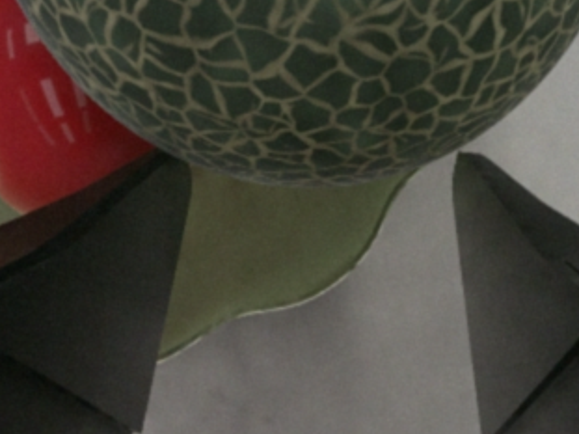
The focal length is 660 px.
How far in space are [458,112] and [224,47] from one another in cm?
4.3

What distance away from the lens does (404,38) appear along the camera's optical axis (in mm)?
97

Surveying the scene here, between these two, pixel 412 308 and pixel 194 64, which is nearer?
pixel 194 64

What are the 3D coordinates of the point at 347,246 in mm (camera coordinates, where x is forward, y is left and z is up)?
(177, -16, -8)

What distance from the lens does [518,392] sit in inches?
3.91

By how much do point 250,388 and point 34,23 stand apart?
152 millimetres

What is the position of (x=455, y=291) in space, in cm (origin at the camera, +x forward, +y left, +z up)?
(23.2, -5.9, -2.7)

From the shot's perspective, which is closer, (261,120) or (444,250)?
(261,120)

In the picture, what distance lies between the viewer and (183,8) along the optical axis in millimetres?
96

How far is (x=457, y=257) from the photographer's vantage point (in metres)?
0.233

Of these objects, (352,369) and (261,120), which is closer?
(261,120)

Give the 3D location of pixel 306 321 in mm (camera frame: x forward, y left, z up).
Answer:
(236, -6, -37)

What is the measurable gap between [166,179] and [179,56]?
0.136 feet

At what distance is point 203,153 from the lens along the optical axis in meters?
0.125

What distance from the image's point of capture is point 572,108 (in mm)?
233

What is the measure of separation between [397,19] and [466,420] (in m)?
0.173

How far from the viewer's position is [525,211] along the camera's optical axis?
10.5 centimetres

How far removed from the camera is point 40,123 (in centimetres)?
16.6

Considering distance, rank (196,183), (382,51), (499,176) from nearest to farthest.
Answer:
(382,51) < (499,176) < (196,183)

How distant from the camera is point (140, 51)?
0.104m

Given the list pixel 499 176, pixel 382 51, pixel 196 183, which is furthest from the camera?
pixel 196 183
